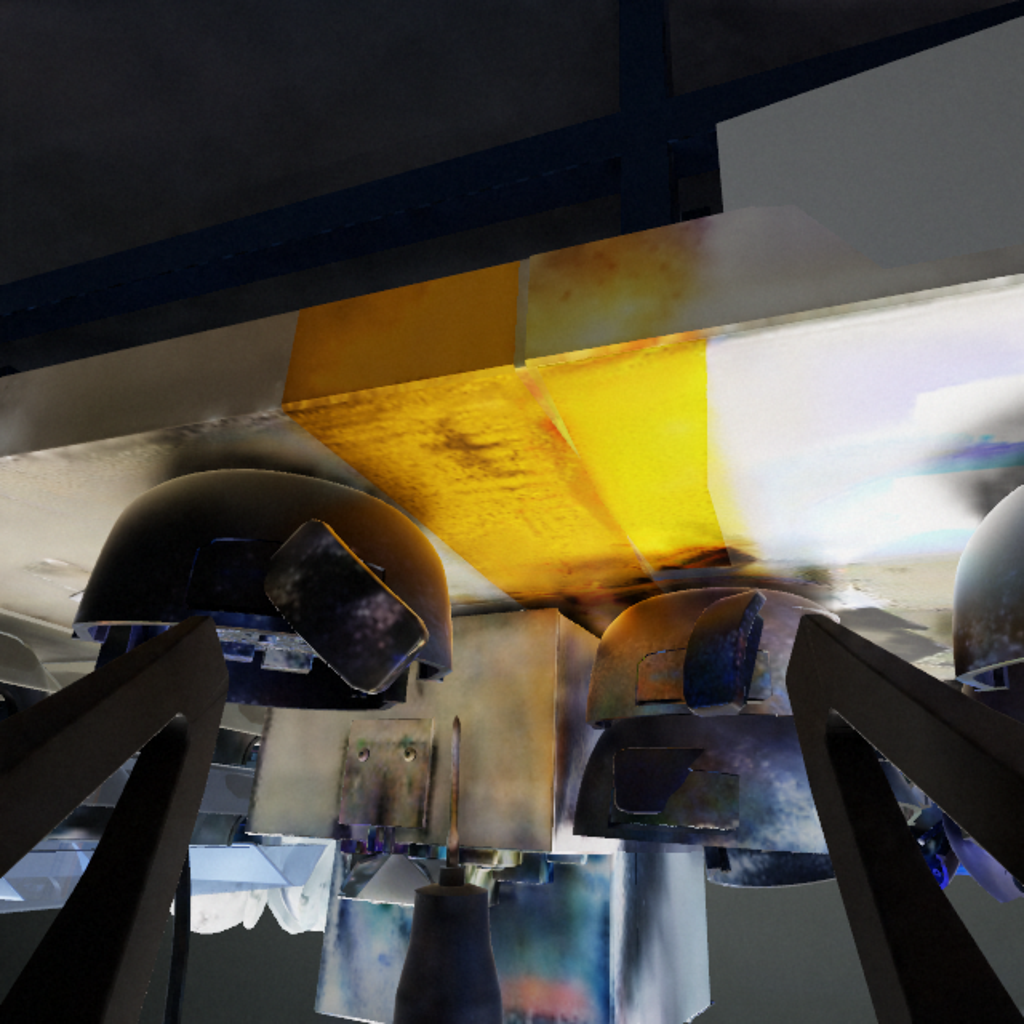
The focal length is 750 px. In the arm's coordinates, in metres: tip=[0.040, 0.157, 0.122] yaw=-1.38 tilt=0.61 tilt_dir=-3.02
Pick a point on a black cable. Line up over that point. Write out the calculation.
Black cable: at (184, 903)
Going straight down, the gripper lands at: (521, 381)
Gap right in the image ≈ -0.102 m
Gap up in the image ≈ -0.157 m
Image right, in the arm's axes = (cos(yaw), sin(yaw)) = (cos(-1.38), sin(-1.38)) = (0.190, -0.982)
Image up, in the arm's axes = (-sin(yaw), cos(yaw)) = (0.982, 0.190)
Move = gap right × image right + gap up × image up = -0.102 × (0.190, -0.982) + (-0.157) × (0.982, 0.190) = (-0.174, 0.070) m
Goal = tip + move = (0.040, 0.157) + (-0.174, 0.070) = (-0.134, 0.227) m
Distance to move = √((-0.174)² + 0.070²) = 0.188 m
Lined up already (within 0.02 m)? 0.188 ≥ 0.02, so no
